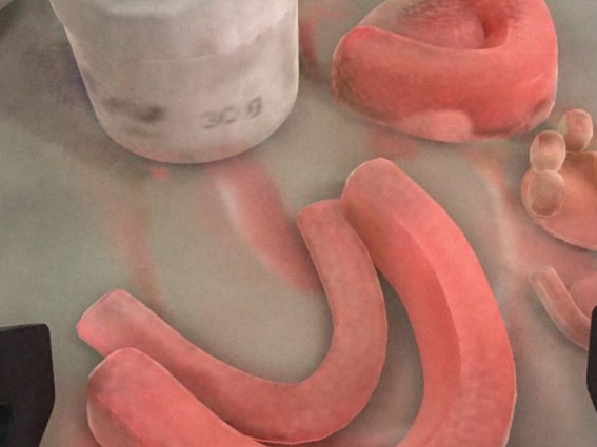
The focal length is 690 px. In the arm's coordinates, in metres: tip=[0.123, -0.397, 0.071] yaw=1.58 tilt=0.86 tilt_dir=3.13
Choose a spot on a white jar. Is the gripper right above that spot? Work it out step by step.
White jar: pixel (152, 101)
Where the gripper would land: (319, 372)
Gap right in the image ≈ -0.033 m
Gap up in the image ≈ 0.046 m
Image right, in the arm's axes = (cos(yaw), sin(yaw)) = (cos(1.58), sin(1.58)) = (-0.009, 1.000)
Image up, in the arm's axes = (-sin(yaw), cos(yaw)) = (-1.000, -0.009)
Move = gap right · image right + gap up · image up = -0.033 · (-0.009, 1.000) + 0.046 · (-1.000, -0.009) = (-0.046, -0.033) m
Goal = tip + move = (0.123, -0.397) + (-0.046, -0.033) = (0.077, -0.430) m
Distance to move = √((-0.046)² + (-0.033)²) = 0.057 m
Lined up (within 0.02 m)? 0.057 ≥ 0.02, so no
